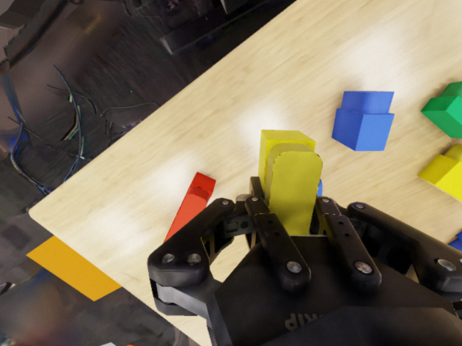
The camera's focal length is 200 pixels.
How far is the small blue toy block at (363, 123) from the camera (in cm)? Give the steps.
Actual size ~ 6.1 cm
Opposite edges: (363, 91), (363, 151)
Apparent size = 151 - 91 = 60 px
Distance from the camera = focal length * actual size / apparent size = 200 * 6.1 / 60 = 20.3 cm
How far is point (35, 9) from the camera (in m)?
0.221
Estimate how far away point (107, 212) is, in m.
0.326
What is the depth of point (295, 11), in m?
0.215
